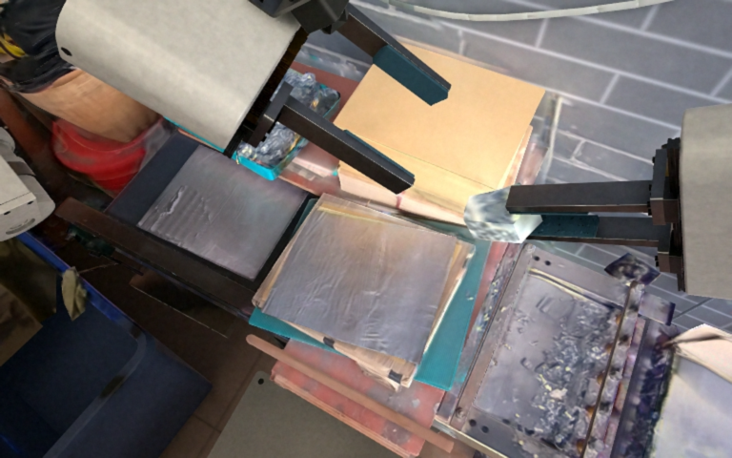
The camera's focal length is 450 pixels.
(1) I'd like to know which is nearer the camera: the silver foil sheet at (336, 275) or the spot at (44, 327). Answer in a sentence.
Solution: In this photo, of the silver foil sheet at (336, 275) and the spot at (44, 327), the one closer to the camera is the silver foil sheet at (336, 275).
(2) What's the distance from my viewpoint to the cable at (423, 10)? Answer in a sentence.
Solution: The cable at (423, 10) sits 67.8 cm from the camera.
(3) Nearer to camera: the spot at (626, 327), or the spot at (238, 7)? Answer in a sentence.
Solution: For the spot at (626, 327) versus the spot at (238, 7), closer to the camera is the spot at (238, 7).
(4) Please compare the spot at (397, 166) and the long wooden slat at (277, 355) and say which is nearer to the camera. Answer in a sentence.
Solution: For the spot at (397, 166) versus the long wooden slat at (277, 355), closer to the camera is the spot at (397, 166).
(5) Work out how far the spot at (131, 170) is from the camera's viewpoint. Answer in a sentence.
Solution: The estimated depth of the spot at (131, 170) from the camera is 120.8 cm.
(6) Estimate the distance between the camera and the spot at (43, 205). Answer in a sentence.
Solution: Looking through the camera, the spot at (43, 205) is about 40.3 cm away.
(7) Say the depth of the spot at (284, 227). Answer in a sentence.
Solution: The camera's distance to the spot at (284, 227) comes out to 78.6 cm.
